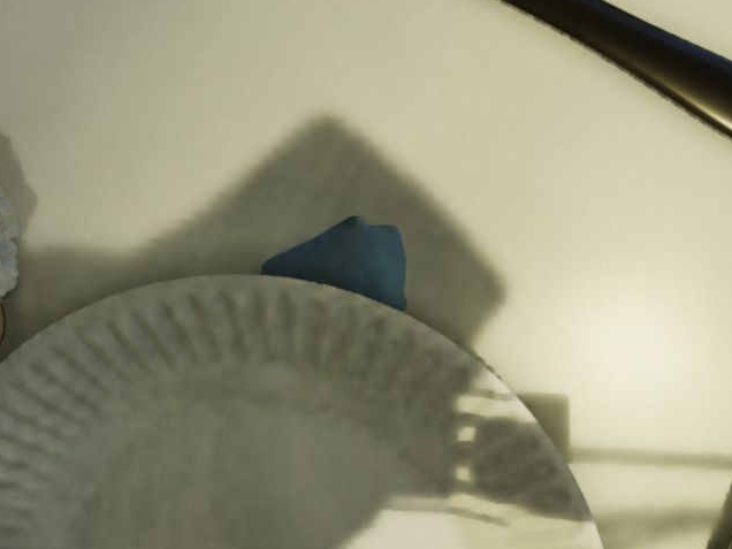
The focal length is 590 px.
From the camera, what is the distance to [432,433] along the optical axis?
0.590 feet

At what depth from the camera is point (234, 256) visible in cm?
19.4

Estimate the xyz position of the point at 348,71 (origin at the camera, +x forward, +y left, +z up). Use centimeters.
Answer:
(18.4, 0.5, 6.2)

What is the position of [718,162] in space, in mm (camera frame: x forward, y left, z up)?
(168, -105, 33)

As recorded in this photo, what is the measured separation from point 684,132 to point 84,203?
18.8 cm

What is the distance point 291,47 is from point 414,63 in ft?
0.125

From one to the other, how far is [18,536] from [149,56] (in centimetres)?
16.1

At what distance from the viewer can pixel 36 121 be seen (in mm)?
202

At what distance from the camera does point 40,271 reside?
205mm

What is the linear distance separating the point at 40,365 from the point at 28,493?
0.158 ft

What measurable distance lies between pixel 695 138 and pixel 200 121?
151 mm

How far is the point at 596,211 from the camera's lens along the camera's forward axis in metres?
0.174

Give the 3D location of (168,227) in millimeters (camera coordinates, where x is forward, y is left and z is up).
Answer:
(197, 62, 15)

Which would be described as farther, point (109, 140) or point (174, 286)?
point (109, 140)

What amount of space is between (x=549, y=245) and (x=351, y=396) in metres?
0.077

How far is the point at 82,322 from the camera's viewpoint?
0.601ft

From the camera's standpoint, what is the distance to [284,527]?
0.196m

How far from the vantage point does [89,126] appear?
0.199 meters

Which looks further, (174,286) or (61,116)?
(61,116)

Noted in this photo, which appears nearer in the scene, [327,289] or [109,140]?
[327,289]

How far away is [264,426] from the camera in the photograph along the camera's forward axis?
195 millimetres
